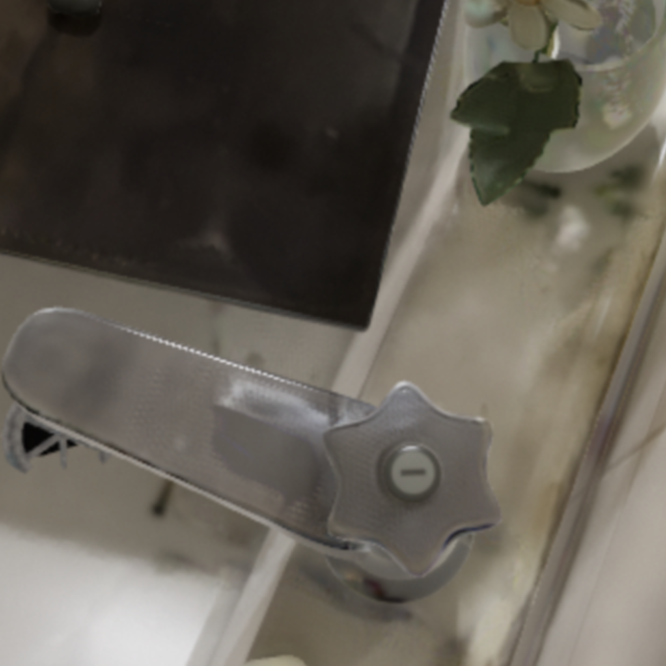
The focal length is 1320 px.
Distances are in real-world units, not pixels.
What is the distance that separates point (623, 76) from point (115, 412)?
181 millimetres

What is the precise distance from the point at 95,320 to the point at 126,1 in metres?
0.143

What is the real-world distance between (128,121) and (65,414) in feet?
0.404

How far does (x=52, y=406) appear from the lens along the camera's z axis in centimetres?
37.8

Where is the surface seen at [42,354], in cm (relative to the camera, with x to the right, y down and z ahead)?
(-8.3, 0.6, 38.3)

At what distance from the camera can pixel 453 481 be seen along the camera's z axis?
337 mm

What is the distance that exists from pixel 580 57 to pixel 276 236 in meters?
0.134

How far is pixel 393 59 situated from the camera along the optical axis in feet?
1.511

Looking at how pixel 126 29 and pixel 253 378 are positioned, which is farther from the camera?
pixel 126 29

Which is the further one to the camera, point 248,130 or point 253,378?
point 248,130

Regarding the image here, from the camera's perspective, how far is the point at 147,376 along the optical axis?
1.250ft

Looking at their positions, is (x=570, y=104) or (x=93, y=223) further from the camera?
(x=93, y=223)

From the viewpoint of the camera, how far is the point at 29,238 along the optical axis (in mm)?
442

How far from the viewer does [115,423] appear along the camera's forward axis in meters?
0.377

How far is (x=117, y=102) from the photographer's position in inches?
18.01

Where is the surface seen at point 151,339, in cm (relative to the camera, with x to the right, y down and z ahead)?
(-5.2, 0.2, 38.4)

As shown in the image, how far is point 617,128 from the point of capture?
16.44 inches
